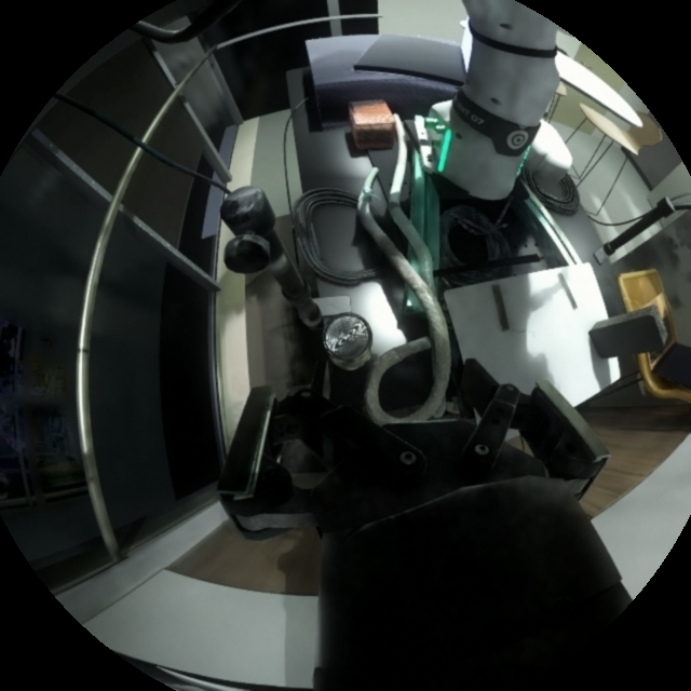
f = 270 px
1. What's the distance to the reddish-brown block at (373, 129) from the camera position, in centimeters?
Approximately 35.8 centimeters.
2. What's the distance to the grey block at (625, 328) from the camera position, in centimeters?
Approximately 20.5 centimeters.
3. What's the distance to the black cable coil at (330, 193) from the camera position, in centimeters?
Approximately 39.3 centimeters.
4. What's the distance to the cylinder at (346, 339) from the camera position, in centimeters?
Approximately 28.9 centimeters.
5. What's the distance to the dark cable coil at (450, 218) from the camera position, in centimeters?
Approximately 34.9 centimeters.
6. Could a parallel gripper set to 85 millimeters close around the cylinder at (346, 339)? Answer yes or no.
yes
